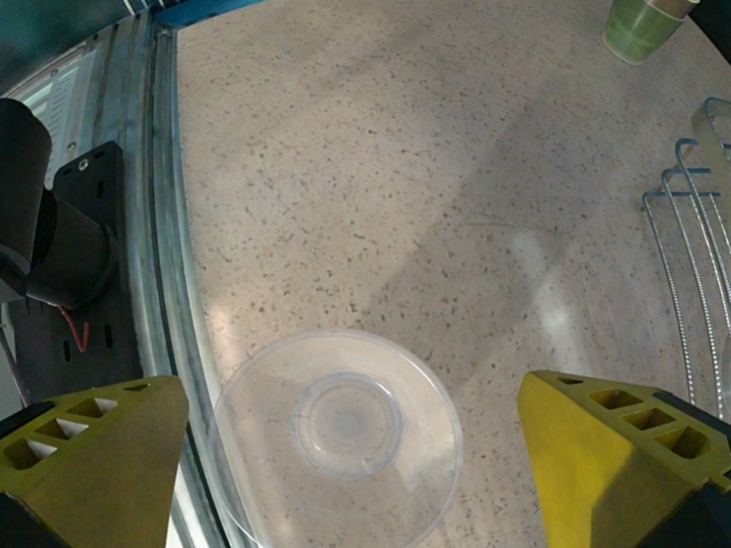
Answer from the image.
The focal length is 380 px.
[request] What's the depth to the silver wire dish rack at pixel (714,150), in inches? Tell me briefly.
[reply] Somewhere near 4.8 in.
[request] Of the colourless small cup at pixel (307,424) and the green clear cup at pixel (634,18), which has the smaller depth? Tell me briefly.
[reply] The colourless small cup, I think.
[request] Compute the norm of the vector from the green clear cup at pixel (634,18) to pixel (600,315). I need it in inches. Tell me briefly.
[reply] Best guess: 11.0 in.
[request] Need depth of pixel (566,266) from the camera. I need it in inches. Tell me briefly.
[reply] Close to 8.6 in.
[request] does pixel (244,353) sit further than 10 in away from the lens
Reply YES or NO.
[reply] NO
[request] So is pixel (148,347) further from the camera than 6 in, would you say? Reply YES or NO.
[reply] YES
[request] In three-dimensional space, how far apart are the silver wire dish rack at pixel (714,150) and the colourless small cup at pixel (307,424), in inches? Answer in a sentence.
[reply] That's roughly 10.0 in.
